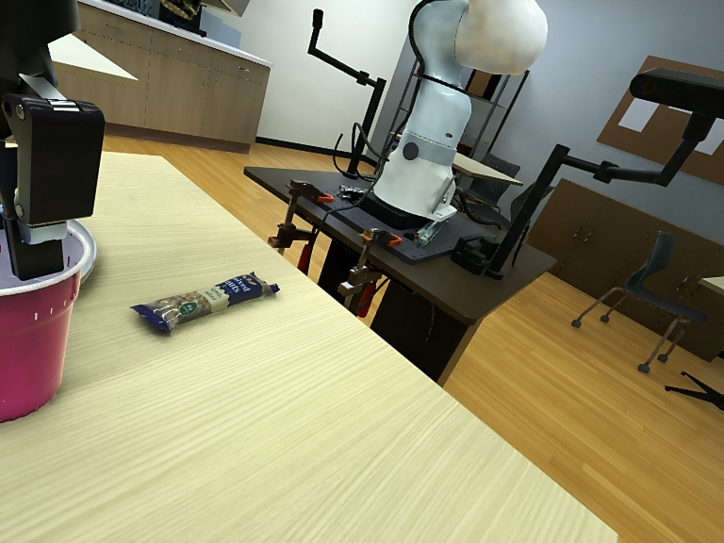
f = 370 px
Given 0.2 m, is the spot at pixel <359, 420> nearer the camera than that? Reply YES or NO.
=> NO
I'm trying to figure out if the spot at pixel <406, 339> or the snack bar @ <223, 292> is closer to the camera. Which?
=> The snack bar @ <223, 292>
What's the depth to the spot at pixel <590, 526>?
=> Roughly 0.334 m
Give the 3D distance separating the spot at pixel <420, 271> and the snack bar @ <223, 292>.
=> Roughly 0.345 m
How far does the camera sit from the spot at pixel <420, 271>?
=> Roughly 0.644 m
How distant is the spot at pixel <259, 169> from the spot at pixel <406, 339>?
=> Roughly 0.708 m
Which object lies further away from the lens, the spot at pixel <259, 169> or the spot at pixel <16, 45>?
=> The spot at pixel <259, 169>
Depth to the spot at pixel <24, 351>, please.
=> Roughly 0.220 m
